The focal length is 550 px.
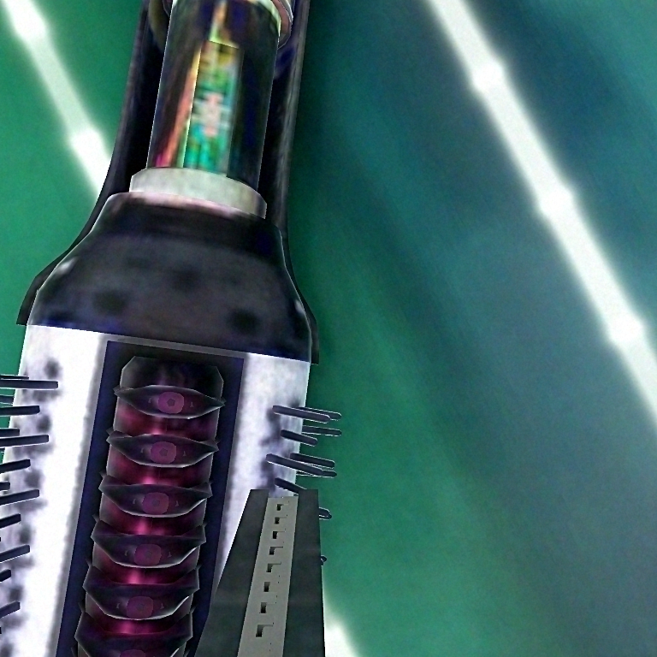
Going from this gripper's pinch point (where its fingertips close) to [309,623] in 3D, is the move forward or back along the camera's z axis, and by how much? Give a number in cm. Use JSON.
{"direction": "back", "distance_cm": 3.2}

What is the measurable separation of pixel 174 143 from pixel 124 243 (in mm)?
28

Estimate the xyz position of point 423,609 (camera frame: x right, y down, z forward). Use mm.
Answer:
(29, 87, 170)

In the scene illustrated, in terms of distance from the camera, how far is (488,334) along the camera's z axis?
17.0cm

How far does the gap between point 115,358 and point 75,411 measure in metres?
0.01

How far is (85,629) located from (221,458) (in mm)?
38

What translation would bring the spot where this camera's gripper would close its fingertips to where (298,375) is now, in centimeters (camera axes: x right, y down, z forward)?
(0.1, -2.5, 3.0)

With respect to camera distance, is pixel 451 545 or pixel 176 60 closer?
pixel 176 60

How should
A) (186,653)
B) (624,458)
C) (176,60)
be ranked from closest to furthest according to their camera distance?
(186,653) → (176,60) → (624,458)

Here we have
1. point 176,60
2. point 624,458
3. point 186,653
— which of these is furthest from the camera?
point 624,458

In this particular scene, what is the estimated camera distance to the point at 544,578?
0.17m

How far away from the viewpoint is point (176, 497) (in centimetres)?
9.4

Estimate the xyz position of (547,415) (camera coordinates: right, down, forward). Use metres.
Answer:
(0.067, 0.027, 0.168)

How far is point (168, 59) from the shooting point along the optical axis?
13.6cm

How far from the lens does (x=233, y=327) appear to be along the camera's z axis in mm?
124

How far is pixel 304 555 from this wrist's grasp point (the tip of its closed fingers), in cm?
2.0

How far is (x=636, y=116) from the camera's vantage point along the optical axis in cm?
16.7

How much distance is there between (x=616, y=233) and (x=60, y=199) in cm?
17.8

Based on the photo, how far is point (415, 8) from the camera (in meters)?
0.17

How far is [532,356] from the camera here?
0.553 feet

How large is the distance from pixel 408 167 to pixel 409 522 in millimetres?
111

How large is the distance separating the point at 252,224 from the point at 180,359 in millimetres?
37

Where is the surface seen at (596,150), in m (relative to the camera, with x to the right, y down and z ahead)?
(0.082, -0.055, 0.168)

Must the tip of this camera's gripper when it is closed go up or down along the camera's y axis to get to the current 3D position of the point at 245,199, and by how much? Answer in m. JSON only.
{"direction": "up", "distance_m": 0.067}

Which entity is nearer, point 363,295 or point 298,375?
point 298,375

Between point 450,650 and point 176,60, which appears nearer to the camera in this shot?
point 176,60

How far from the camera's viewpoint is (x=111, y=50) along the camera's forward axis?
0.596 feet
